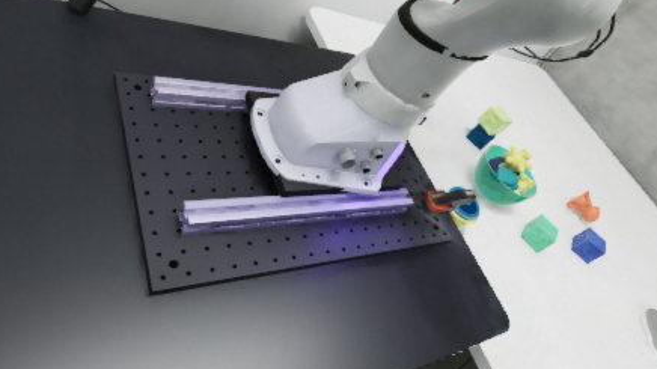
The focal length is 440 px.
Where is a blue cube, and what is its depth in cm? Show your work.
Location: (583, 247)
Edge pixels: (578, 256), (599, 235)
Size in the image = √((599 - 578)² + (256 - 235)²) = 30 px
True size ≈ 7.5 cm
Depth = focal length × true size / size in the image = 440 × 7.5 / 30 = 110.0 cm
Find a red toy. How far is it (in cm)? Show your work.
Location: (580, 207)
Edge pixels: (575, 196), (593, 221)
Size in the image = √((593 - 575)² + (221 - 196)²) = 31 px
True size ≈ 8.5 cm
Depth = focal length × true size / size in the image = 440 × 8.5 / 31 = 120.6 cm
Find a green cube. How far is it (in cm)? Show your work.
Location: (547, 235)
Edge pixels: (529, 222), (551, 244)
Size in the image = √((551 - 529)² + (244 - 222)²) = 31 px
True size ≈ 6.7 cm
Depth = focal length × true size / size in the image = 440 × 6.7 / 31 = 95.1 cm
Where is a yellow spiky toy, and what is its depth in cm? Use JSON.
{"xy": [510, 163], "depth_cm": 99.7}
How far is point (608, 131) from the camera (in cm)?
173.1
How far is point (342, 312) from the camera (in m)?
0.539
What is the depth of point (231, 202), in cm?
50.8
